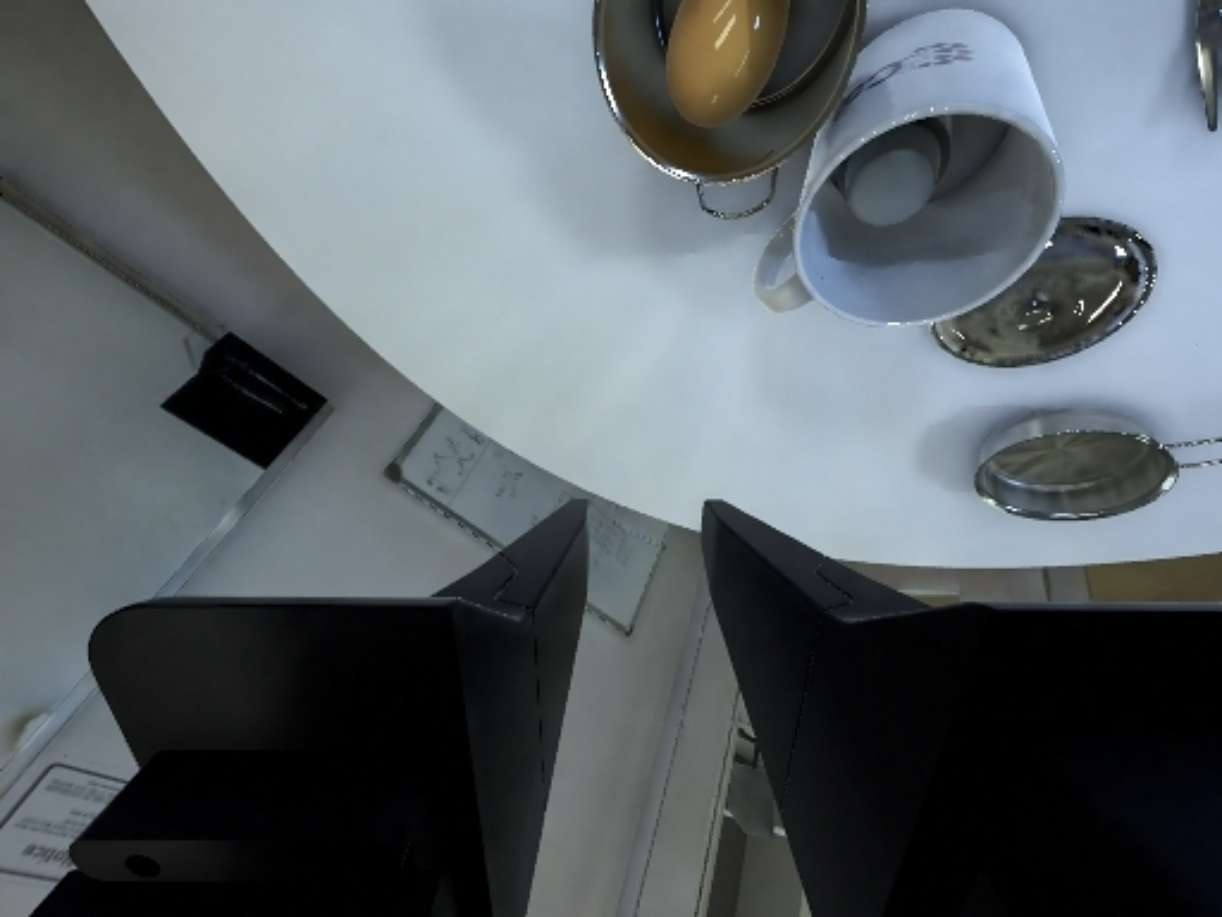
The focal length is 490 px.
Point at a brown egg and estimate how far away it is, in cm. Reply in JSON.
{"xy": [707, 46], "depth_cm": 19.3}
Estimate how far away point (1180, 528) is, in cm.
36.0
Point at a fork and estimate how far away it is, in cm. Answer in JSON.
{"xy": [1208, 51], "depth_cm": 18.0}
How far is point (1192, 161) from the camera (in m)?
0.208
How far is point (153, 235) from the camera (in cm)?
97.7
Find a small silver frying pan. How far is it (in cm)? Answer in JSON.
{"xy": [1118, 457], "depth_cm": 33.0}
